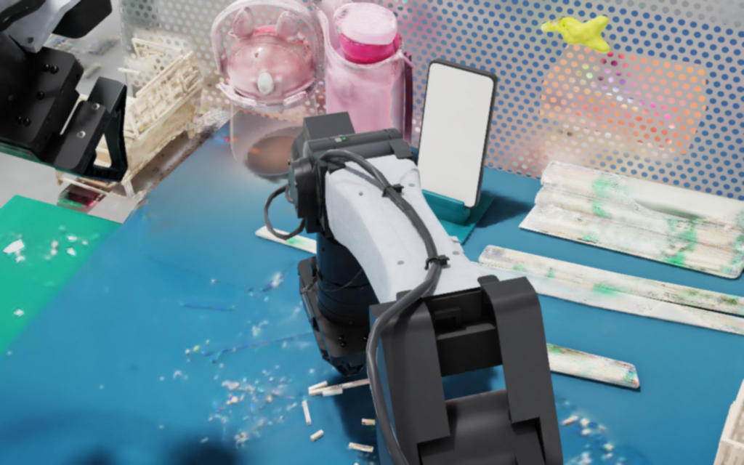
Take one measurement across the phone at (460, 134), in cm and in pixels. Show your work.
Real span ≈ 7.4 cm
Endpoints: (420, 128), (488, 138)
Apparent span = sqrt((488 - 420)^2 + (138 - 128)^2) = 69 px
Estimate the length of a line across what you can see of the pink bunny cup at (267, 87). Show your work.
Real span ≈ 10.3 cm
Endpoints: (219, 87), (316, 87)
Apparent span = 316 - 219 = 97 px
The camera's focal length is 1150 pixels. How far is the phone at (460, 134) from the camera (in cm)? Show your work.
Depth = focal length * real span / apparent span = 1150 * 7.4 / 69 = 123.3 cm
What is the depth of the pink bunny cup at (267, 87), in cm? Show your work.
Depth = focal length * real span / apparent span = 1150 * 10.3 / 97 = 122.1 cm
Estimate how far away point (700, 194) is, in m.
1.19
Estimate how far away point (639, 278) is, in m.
1.14
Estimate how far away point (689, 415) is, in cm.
101.2
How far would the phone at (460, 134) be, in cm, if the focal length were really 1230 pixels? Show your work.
Depth = focal length * real span / apparent span = 1230 * 7.4 / 69 = 131.9 cm
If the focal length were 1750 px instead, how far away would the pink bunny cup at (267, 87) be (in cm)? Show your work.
Depth = focal length * real span / apparent span = 1750 * 10.3 / 97 = 185.8 cm
